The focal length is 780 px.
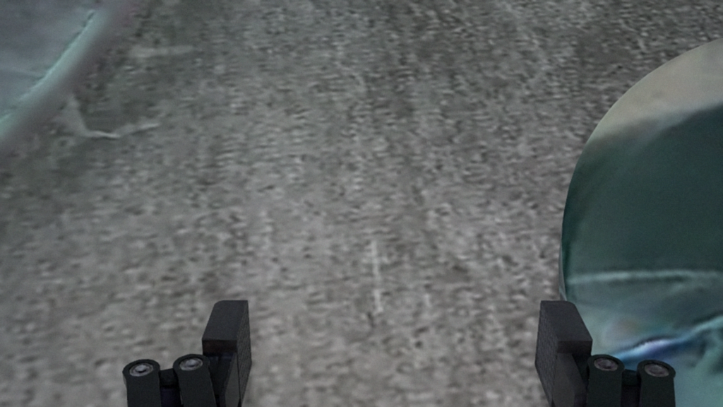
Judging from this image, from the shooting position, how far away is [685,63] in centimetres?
24.0

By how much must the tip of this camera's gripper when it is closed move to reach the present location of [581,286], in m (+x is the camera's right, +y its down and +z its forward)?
(0.046, -0.012, 0.003)

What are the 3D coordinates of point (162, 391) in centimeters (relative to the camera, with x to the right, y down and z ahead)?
(-4.1, 3.8, 16.0)

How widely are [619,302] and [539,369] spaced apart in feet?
0.083

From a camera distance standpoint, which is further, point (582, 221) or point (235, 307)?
point (582, 221)

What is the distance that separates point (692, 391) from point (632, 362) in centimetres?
1.4

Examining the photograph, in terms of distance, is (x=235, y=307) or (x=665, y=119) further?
(x=665, y=119)

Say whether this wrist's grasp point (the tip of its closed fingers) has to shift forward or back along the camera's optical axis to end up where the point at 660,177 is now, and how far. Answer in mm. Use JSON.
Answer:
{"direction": "forward", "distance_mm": 24}

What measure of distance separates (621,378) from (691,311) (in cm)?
4.0

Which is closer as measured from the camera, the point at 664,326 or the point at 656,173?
the point at 664,326

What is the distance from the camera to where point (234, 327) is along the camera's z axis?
175 mm

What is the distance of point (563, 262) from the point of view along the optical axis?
19.7cm

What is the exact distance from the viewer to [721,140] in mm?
220

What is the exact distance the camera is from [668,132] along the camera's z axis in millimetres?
222

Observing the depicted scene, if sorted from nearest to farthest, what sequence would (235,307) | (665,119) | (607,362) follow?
(607,362) < (235,307) < (665,119)

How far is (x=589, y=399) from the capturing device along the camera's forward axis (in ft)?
0.493

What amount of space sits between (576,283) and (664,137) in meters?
0.059

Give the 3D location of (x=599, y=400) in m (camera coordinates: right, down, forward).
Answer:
(0.046, 0.038, 0.150)

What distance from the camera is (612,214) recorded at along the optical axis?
20.5 centimetres

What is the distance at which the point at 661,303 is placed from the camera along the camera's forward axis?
0.188m

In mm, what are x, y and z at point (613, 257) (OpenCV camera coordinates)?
(63, 14, 196)

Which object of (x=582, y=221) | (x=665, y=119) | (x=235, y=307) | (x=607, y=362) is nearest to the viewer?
(x=607, y=362)

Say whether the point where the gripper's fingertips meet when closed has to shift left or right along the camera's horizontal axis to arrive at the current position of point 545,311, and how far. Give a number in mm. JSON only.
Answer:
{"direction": "right", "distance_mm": 35}

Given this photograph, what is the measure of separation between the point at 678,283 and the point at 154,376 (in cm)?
12.5

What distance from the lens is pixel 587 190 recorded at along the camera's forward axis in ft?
0.688

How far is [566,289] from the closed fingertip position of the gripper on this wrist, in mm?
44
